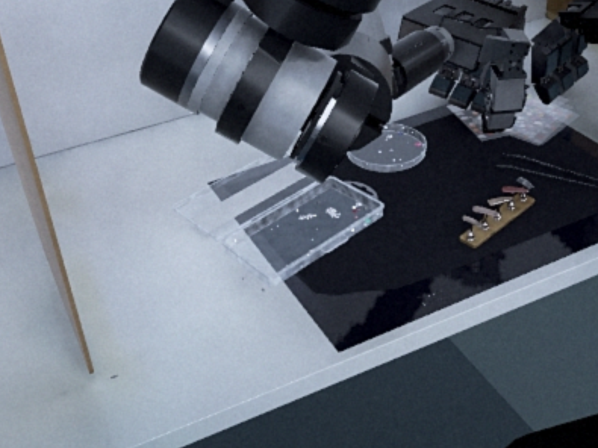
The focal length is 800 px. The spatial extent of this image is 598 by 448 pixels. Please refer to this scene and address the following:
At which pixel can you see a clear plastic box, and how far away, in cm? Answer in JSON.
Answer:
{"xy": [267, 233], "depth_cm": 88.4}

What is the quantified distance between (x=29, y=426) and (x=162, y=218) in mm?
298

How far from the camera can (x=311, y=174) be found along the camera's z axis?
500 millimetres

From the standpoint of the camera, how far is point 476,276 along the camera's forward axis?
2.672ft

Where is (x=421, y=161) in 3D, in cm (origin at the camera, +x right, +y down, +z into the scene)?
(15.2, -7.8, 98.8)

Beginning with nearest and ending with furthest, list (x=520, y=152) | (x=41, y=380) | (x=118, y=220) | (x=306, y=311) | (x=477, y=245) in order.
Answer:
(x=41, y=380), (x=306, y=311), (x=477, y=245), (x=118, y=220), (x=520, y=152)

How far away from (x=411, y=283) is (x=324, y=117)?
0.370 meters

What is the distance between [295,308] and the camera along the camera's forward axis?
2.598ft

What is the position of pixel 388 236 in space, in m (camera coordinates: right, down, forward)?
(0.097, 0.014, 0.872)

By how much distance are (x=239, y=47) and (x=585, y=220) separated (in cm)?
54.5

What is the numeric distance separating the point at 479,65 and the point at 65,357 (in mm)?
528

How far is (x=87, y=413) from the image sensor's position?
700 millimetres

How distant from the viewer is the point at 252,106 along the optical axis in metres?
0.471

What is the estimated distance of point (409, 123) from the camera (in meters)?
1.062

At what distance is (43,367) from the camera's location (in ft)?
2.449

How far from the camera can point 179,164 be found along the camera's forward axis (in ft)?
3.318

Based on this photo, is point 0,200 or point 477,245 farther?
point 0,200

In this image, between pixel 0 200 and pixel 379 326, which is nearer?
pixel 379 326

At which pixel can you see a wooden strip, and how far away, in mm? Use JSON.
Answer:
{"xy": [491, 218], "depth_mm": 882}
